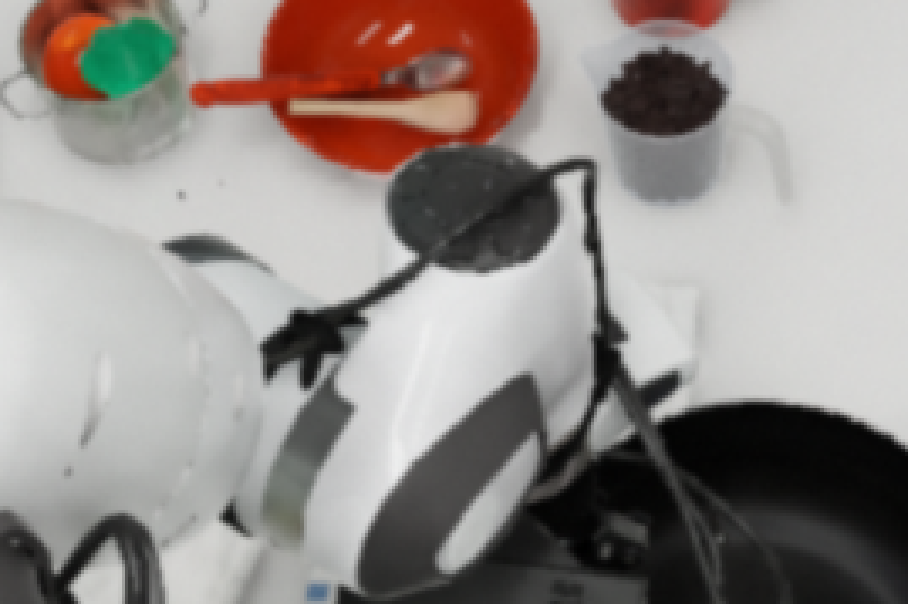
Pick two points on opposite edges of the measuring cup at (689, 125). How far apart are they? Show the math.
Real size ≈ 10.2 cm
Edges: (659, 20), (709, 191)
Size in the image = √((709 - 659)² + (191 - 20)²) = 178 px
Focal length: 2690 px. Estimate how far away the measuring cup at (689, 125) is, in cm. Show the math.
Distance from the camera = focal length × real size / size in the image = 2690 × 10.2 / 178 = 154.1 cm
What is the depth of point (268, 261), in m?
1.571
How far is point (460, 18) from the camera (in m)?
1.613
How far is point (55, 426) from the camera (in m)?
0.749
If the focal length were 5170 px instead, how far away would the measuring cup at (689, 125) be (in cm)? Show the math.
Distance from the camera = focal length × real size / size in the image = 5170 × 10.2 / 178 = 296.3 cm
